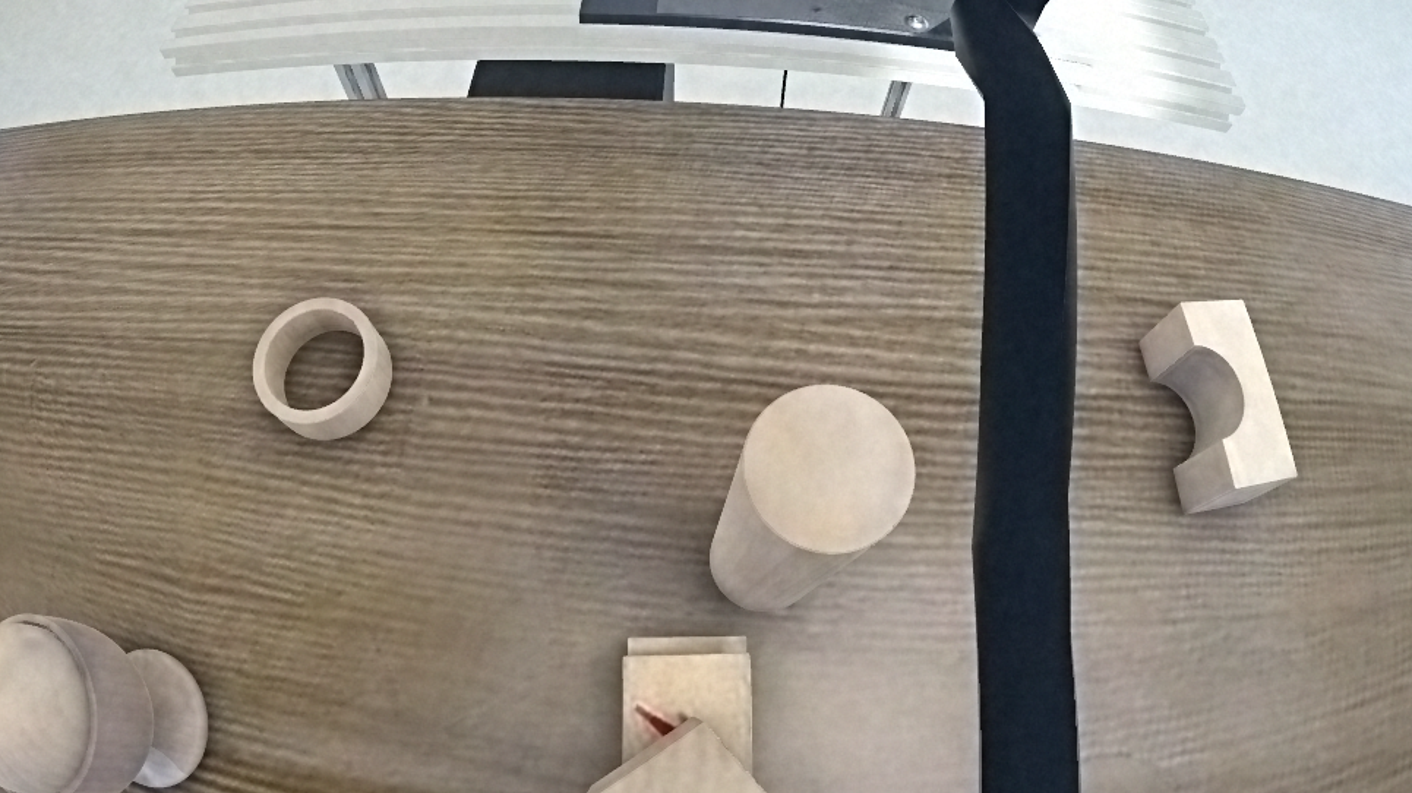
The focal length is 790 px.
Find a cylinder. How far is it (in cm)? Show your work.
Pixel: (840, 473)
Edges: (733, 477), (893, 529)
Size in the image = √((893 - 733)² + (529 - 477)²) = 168 px
Real size ≈ 2.9 cm
Depth = focal length · real size / size in the image = 790 · 2.9 / 168 = 13.6 cm
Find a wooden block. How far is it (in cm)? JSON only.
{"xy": [1232, 445], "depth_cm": 19.2}
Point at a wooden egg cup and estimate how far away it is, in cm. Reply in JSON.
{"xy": [144, 742], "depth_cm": 14.8}
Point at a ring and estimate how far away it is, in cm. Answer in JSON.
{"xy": [269, 391], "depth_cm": 21.4}
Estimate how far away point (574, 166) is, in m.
0.27
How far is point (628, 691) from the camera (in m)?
0.17
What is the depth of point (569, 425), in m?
0.23
